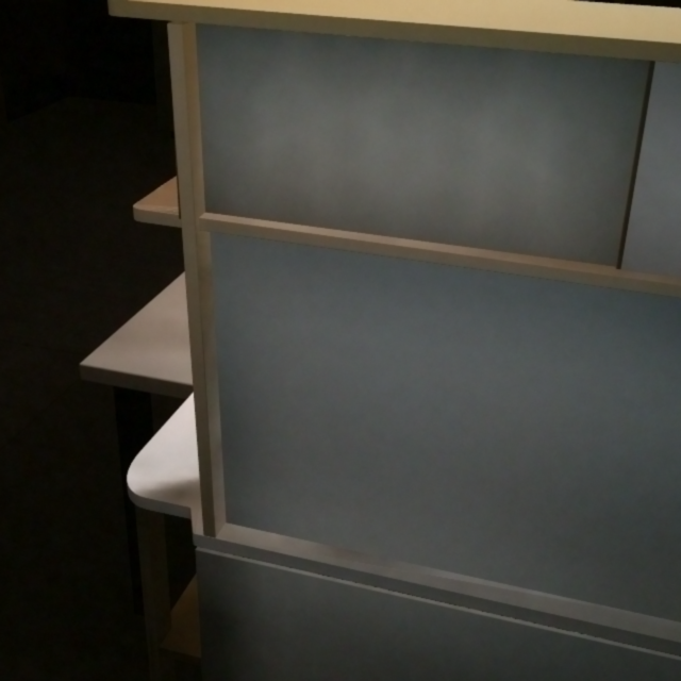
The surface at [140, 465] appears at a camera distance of 87 cm.
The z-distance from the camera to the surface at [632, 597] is 71 cm.
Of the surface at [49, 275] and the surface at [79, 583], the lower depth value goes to the surface at [79, 583].
